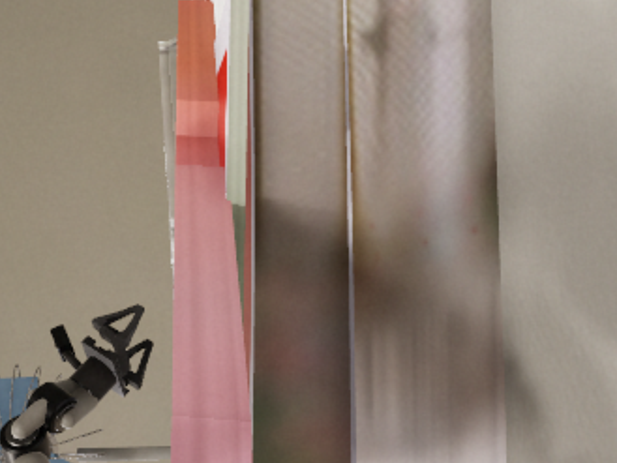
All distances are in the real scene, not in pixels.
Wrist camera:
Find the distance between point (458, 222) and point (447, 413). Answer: 4.1 cm.
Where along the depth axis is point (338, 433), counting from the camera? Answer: 16.2 cm.
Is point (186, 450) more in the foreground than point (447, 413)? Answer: Yes.
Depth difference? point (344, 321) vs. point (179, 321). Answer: 4.0 cm.
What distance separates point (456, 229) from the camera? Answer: 15.9 cm.
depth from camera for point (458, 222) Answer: 15.9 cm.
